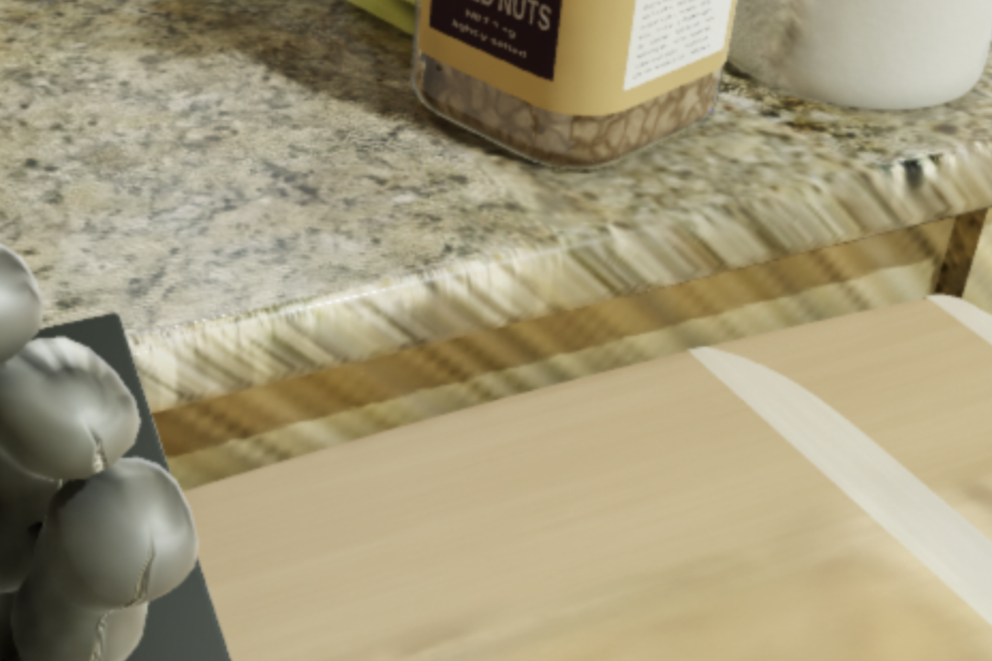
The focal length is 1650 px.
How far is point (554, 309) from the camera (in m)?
0.698
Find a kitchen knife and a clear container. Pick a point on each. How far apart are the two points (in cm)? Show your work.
Kitchen knife: pixel (60, 642), depth ~ 33.7 cm
Clear container: pixel (565, 24), depth ~ 69.1 cm
Gap across the image ~ 25.6 cm
Depth gap = 69.1 - 33.7 = 35.4 cm
Distance = sqrt(gap across the image**2 + depth gap**2) = sqrt(25.6**2 + 35.4**2) = 43.7 cm
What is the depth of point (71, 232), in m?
0.679
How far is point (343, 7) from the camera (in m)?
0.875
